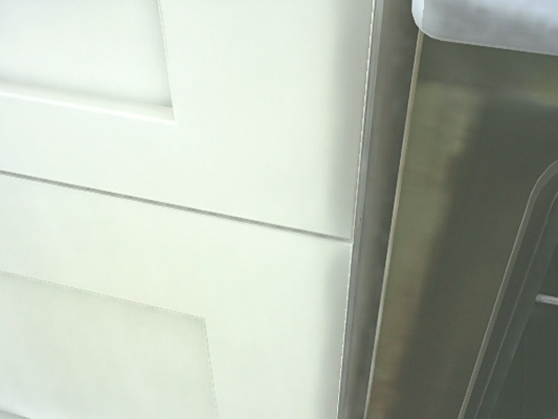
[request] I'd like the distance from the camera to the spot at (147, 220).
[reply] 26.8 centimetres
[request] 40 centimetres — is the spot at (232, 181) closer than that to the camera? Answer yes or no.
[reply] Yes
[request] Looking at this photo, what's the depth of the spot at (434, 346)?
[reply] 31.6 centimetres
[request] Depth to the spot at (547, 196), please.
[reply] 23.5 centimetres
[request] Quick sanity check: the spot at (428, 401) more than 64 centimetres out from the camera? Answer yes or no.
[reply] No
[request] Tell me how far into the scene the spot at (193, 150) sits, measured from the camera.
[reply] 23.5 centimetres
